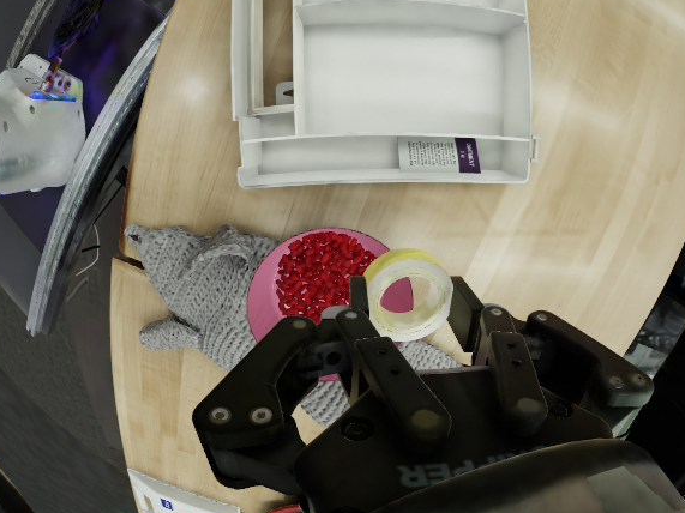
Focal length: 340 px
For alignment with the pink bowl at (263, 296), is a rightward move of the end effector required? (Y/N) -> N
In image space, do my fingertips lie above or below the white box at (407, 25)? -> below
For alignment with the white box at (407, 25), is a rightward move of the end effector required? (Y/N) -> Y
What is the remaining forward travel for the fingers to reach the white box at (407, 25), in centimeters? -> 10.2 cm
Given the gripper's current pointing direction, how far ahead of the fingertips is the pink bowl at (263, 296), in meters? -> 0.082 m
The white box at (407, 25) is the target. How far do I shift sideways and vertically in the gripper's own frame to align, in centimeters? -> right 1.7 cm, up 16.5 cm
